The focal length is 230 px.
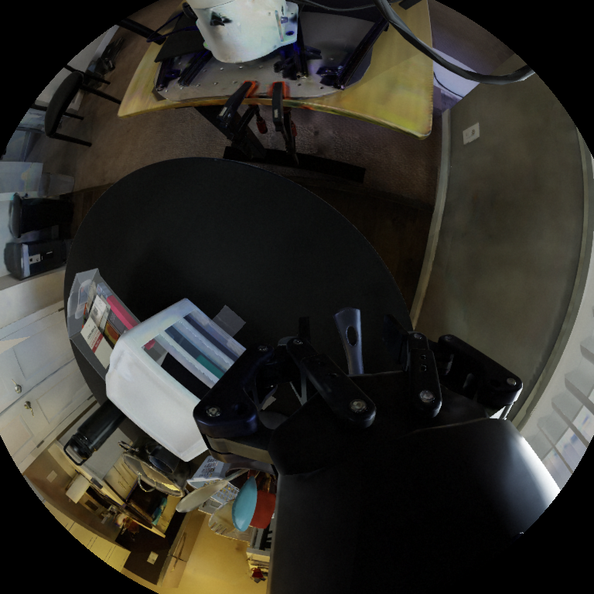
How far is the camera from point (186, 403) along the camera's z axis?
239 mm

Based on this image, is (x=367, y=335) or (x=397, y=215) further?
(x=397, y=215)

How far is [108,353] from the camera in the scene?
0.914 feet

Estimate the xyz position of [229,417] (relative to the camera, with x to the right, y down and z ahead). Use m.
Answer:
(-0.023, 0.040, 0.066)

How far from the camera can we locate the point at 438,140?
0.830 metres

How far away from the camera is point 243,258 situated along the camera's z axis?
1.165ft

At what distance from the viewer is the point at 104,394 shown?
53.2 cm

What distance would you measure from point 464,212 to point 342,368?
32.69 inches

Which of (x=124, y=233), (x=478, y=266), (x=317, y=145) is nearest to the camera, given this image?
(x=124, y=233)

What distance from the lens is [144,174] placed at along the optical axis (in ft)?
1.061

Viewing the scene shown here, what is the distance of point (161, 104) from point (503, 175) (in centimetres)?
99.3

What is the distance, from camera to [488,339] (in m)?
0.513

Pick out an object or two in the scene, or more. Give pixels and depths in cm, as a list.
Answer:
- light spoon [192,498]: 25.0 cm
- turquoise spoon [240,518]: 17.7 cm
- black water bottle [97,425]: 38.3 cm
- frying pan [354,361]: 28.8 cm

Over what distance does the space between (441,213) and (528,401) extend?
90.1 centimetres

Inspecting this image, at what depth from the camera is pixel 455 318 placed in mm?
721

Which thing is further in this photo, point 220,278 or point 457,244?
point 457,244

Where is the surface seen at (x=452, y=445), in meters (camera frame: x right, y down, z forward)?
(0.027, 0.026, 0.026)

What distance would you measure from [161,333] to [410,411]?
320 mm
